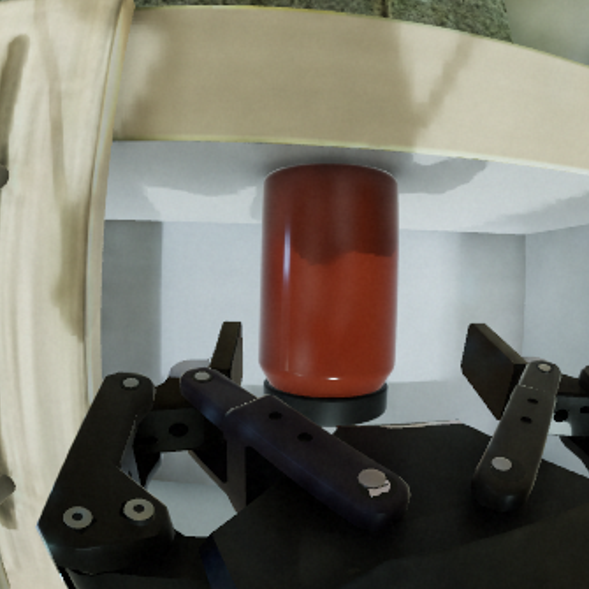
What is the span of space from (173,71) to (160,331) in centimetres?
31.8

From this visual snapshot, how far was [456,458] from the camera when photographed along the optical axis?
3.22 inches

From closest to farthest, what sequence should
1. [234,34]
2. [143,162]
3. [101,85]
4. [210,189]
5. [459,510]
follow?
[459,510] < [101,85] < [234,34] < [143,162] < [210,189]

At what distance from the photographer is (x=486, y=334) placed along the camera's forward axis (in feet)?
0.461

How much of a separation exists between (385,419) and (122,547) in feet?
1.417

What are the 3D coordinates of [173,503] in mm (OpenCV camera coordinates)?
(-123, 221, 391)

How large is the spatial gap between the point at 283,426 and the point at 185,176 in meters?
0.175

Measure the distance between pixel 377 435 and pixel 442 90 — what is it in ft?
0.494

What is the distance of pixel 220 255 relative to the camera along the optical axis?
1.414 ft

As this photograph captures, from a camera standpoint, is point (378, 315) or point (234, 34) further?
point (378, 315)

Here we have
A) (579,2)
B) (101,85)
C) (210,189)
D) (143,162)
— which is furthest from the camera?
(579,2)

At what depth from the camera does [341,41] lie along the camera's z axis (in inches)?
6.30

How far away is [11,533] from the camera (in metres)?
0.140

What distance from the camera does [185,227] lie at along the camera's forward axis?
42.6 centimetres

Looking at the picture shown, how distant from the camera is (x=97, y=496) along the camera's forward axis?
0.211ft

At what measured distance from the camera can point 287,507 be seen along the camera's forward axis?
0.232 ft

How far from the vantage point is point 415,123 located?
16.5 cm

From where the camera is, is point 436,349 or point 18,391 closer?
point 18,391

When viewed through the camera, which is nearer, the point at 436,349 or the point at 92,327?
the point at 92,327

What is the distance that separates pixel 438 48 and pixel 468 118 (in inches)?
1.46

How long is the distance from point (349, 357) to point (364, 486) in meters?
0.119

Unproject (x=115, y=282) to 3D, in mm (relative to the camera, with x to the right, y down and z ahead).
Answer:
(-191, -10, 422)

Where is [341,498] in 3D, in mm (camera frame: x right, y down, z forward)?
(8, 35, 66)
